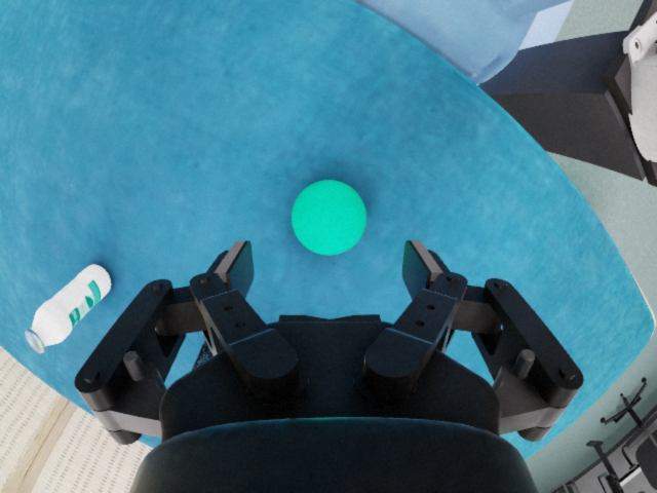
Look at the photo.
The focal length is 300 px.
Q: what depth is the spot at pixel (547, 310) at
A) 30.1 cm B) 16.9 cm
A: A)
Q: Which is the more distant of the green ball located at (325, 216) and the spot at pixel (465, 160)?
A) the spot at pixel (465, 160) B) the green ball located at (325, 216)
A: A)
Q: Camera distance of the spot at pixel (123, 379)?
A) 6.5 cm B) 3.3 cm
A: A)
Q: Next, the distance between the spot at pixel (538, 327) and the green ball located at (325, 216).
A) 14.2 cm B) 10.0 cm
A: A)
Q: Looking at this photo, would you say the spot at pixel (387, 447) is nearer to the camera than the spot at pixel (195, 176)?
A) No B) Yes
A: B)
Q: As seen in the photo, which lies farther from the camera: the spot at pixel (538, 327) or the spot at pixel (275, 308)?
A) the spot at pixel (538, 327) B) the spot at pixel (275, 308)
A: B)
Q: What's the 3D distance the spot at pixel (123, 379) to the spot at pixel (195, 176)?
A) 95.9 cm B) 43.9 cm C) 209.7 cm D) 20.1 cm
A: D)
Q: The spot at pixel (387, 447) from the spot at pixel (275, 308), distance?
A) 7.8 cm B) 11.8 cm C) 17.8 cm D) 26.9 cm
A: D)
